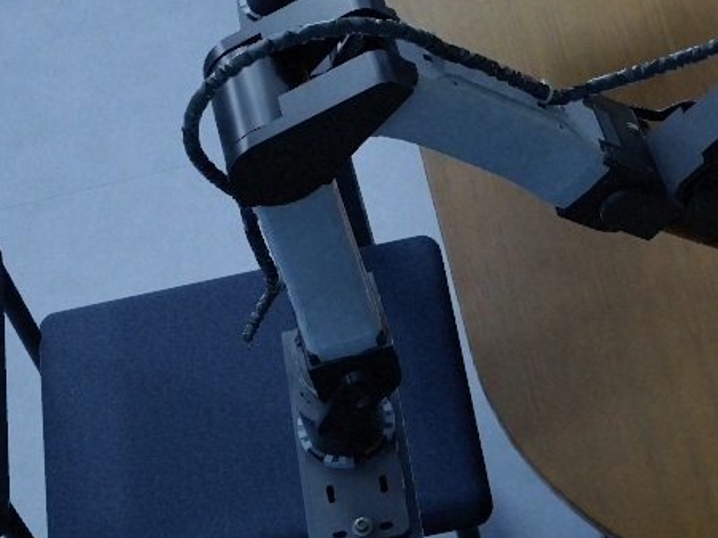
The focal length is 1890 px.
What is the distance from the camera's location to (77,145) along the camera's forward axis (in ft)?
8.481

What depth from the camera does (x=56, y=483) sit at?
1.805 metres

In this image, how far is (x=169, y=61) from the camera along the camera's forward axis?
2.647m

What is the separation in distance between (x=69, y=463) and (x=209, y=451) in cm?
13.8

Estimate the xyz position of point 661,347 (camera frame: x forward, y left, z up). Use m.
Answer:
(1.477, -0.234, -0.061)

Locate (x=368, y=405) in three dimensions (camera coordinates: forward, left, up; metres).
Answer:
(1.353, -0.007, -0.097)

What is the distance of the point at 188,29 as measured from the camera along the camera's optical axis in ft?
8.781

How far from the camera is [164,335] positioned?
1883 mm

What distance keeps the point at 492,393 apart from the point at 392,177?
1010mm

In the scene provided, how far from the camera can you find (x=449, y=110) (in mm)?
1144

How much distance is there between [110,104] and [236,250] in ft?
1.091

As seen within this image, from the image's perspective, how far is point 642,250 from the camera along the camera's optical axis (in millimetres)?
1532

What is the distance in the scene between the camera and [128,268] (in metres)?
2.448

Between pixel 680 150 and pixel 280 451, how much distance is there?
0.646 metres

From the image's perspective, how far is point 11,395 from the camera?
2.363 m

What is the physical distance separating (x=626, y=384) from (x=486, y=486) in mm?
309

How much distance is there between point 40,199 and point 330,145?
1483 millimetres

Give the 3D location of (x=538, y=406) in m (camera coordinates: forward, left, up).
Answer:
(1.464, -0.138, -0.106)
